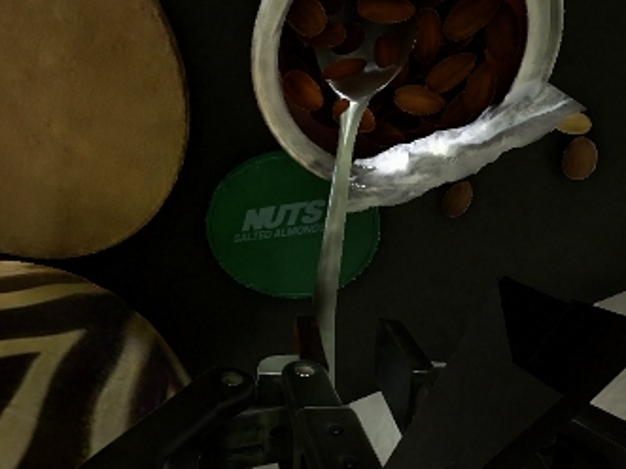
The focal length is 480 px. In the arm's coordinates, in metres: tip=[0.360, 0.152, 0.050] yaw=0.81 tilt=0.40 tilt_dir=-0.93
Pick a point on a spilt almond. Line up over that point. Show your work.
Spilt almond: pixel (587, 157)
Spot straight below the gripper: (332, 213)
Gap right in the image ~ 0.102 m
Gap up in the image ~ 0.041 m
Image right, in the arm's axes = (cos(yaw), sin(yaw)) = (cos(0.81), sin(0.81)) = (0.689, 0.724)
Image up, in the arm's axes = (-sin(yaw), cos(yaw)) = (-0.724, 0.689)
Move = gap right * image right + gap up * image up = 0.102 * (0.689, 0.724) + 0.041 * (-0.724, 0.689) = (0.041, 0.102) m
Goal = tip + move = (0.360, 0.152) + (0.041, 0.102) = (0.401, 0.254) m
Length of the move = sqrt(0.041**2 + 0.102**2) = 0.110 m
Already lined up (within 0.02 m)? 0.110 >= 0.02, so no
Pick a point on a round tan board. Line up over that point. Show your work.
Round tan board: pixel (21, 152)
Spot straight below the gripper: (332, 213)
Gap right in the image ~ -0.152 m
Gap up in the image ~ 0.022 m
Image right, in the arm's axes = (cos(yaw), sin(yaw)) = (cos(0.81), sin(0.81)) = (0.689, 0.724)
Image up, in the arm's axes = (-sin(yaw), cos(yaw)) = (-0.724, 0.689)
Move = gap right * image right + gap up * image up = -0.152 * (0.689, 0.724) + 0.022 * (-0.724, 0.689) = (-0.121, -0.095) m
Goal = tip + move = (0.360, 0.152) + (-0.121, -0.095) = (0.239, 0.057) m
Length of the move = sqrt((-0.121)**2 + (-0.095)**2) = 0.154 m
Already lined up (within 0.02 m)? 0.154 >= 0.02, so no
